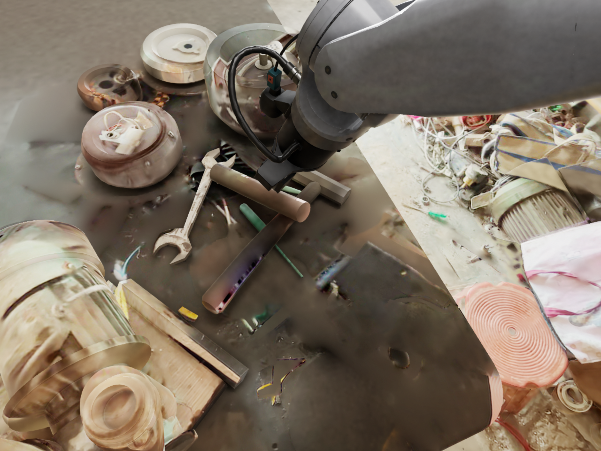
Given the motor housing at (x=170, y=45) and the hammer at (x=242, y=272), the farther one from the lens is the motor housing.
Given the green screwdriver at (x=260, y=224) and point (x=53, y=234), the farther one from the lens is the green screwdriver at (x=260, y=224).
Given the ribbed cylinder at (x=547, y=207) and the spanner at (x=174, y=239), the farther one from the lens is the ribbed cylinder.
Given the round motor component at (x=108, y=88) and the round brownish housing at (x=153, y=144), the farther one from the lens is the round motor component.
Given the brown pipe at (x=285, y=201) and point (x=52, y=301), the farther one from the lens is the brown pipe at (x=285, y=201).
